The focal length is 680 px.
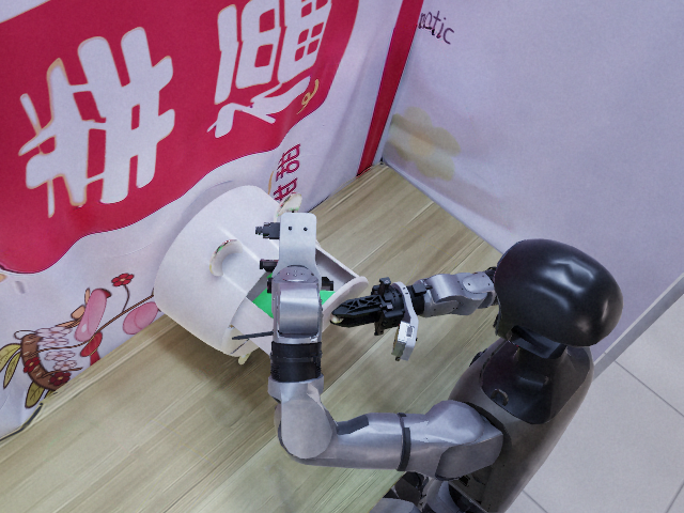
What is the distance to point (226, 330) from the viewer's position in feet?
3.358

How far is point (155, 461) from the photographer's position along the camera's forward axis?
1.052 meters

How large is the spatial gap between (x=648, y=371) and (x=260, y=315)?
67.38 inches

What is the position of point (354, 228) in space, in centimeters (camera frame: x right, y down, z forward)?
(2.5, -5.9, 140.8)

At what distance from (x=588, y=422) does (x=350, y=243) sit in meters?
1.158

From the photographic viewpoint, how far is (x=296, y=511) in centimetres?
104.5

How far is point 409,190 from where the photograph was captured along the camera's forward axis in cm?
150.1

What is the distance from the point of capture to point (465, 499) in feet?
3.562

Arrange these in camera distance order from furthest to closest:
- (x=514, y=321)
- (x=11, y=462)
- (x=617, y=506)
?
(x=617, y=506) → (x=11, y=462) → (x=514, y=321)

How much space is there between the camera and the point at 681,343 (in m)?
2.342

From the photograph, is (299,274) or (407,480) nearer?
(299,274)

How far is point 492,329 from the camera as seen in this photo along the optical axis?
4.315 feet

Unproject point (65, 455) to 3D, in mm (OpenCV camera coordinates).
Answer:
(-421, 303, 1033)

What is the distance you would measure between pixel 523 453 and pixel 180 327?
63.8 centimetres

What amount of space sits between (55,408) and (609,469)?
160.4cm

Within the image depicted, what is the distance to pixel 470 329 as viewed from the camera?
1.306 meters

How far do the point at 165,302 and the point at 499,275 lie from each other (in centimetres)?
55.1

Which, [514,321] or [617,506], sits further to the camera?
[617,506]

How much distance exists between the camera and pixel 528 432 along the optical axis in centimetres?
82.0

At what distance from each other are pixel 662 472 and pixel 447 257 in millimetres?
1165

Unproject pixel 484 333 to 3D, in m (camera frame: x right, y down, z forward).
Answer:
(0.275, 0.149, 1.306)

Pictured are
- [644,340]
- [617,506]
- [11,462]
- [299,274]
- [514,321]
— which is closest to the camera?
[514,321]
